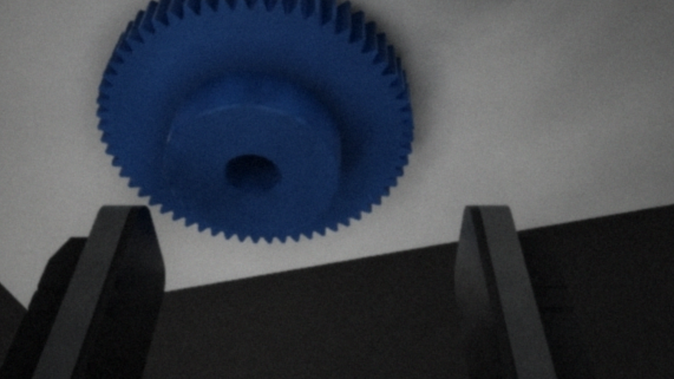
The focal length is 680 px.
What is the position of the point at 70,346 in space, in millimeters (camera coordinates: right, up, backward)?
(-36, -21, -92)

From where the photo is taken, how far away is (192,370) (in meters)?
0.228

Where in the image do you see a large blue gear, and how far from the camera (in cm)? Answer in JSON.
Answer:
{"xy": [190, 87], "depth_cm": 12.8}

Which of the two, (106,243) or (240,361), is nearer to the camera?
(106,243)

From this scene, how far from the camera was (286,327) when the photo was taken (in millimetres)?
210

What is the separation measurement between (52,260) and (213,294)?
9.2 cm

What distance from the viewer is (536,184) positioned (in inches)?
6.23

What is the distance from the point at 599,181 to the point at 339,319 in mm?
88

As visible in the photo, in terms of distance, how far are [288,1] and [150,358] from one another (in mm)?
145

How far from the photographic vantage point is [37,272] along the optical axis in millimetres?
182

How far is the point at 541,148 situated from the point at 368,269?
0.063m

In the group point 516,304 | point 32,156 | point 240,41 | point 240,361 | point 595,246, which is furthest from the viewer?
point 240,361

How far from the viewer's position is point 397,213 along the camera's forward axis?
0.165 metres

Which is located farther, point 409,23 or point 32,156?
point 32,156

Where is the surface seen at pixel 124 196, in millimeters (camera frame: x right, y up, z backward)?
(-50, -2, -162)

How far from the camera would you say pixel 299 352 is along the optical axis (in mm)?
220

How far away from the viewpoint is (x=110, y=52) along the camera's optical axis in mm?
134

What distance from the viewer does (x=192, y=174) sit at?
0.422 ft
